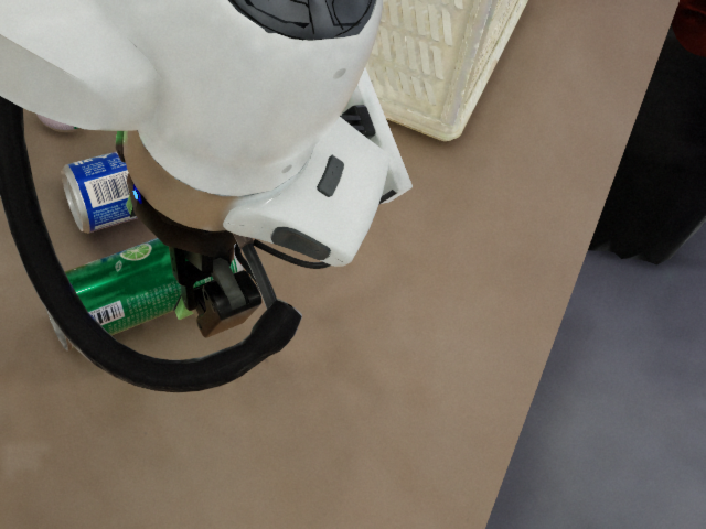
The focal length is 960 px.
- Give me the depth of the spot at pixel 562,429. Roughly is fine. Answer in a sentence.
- The image puts the spot at pixel 562,429 at a depth of 1.71 m.
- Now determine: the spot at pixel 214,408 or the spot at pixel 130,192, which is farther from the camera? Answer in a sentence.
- In this photo, of the spot at pixel 214,408 and the spot at pixel 130,192, the more distant one is the spot at pixel 214,408.
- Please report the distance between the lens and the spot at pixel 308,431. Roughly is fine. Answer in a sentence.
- The image puts the spot at pixel 308,431 at a depth of 0.65 m.
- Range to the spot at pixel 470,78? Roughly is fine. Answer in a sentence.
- From where the picture was taken, the spot at pixel 470,78 is about 0.78 m away.
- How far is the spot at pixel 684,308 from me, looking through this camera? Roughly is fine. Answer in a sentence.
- The spot at pixel 684,308 is at a depth of 1.91 m.
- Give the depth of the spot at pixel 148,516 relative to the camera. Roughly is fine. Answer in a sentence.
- The spot at pixel 148,516 sits 0.61 m from the camera.
